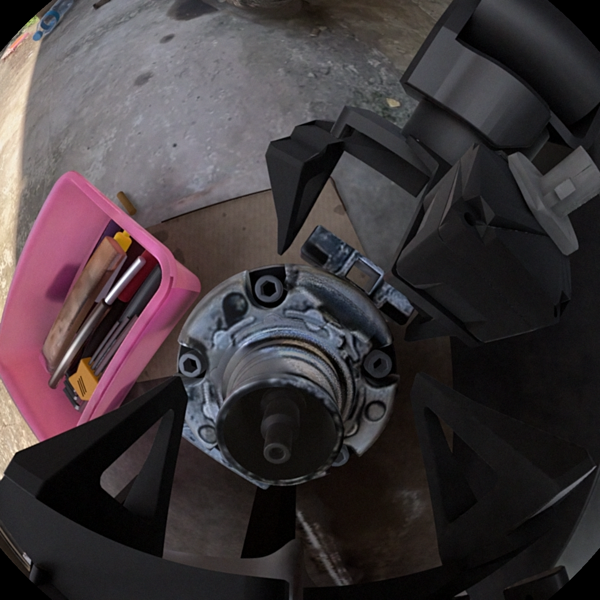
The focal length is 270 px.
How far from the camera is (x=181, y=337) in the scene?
0.121 meters

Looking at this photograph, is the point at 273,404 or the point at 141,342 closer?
the point at 273,404

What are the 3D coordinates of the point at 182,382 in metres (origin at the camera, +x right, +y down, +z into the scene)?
(-0.050, 0.035, 0.103)

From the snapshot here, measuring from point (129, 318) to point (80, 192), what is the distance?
166 millimetres

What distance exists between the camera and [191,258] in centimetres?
30.1

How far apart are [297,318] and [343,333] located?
0.071ft

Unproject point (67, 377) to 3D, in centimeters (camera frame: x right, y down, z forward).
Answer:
(-31.5, 10.5, 25.7)

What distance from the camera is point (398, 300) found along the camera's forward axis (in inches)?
5.77

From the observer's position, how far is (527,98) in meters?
0.047

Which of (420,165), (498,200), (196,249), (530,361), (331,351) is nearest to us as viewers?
(498,200)

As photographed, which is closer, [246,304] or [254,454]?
[254,454]

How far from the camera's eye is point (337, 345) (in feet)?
0.385

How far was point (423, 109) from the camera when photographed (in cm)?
8.2

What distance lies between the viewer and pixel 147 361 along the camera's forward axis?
292 mm

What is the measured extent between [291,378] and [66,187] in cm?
32.6

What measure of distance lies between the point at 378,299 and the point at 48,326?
44.4cm

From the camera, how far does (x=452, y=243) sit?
1.20 inches
